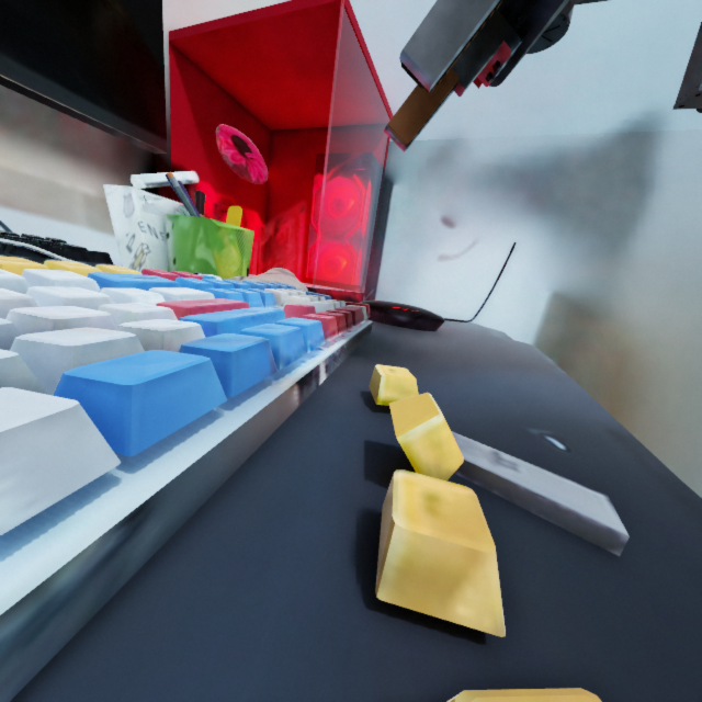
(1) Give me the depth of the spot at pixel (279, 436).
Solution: 7.7 cm.
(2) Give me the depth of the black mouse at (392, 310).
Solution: 32.4 cm.
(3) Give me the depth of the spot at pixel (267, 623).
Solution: 3.6 cm.
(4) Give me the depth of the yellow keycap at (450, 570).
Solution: 3.6 cm.
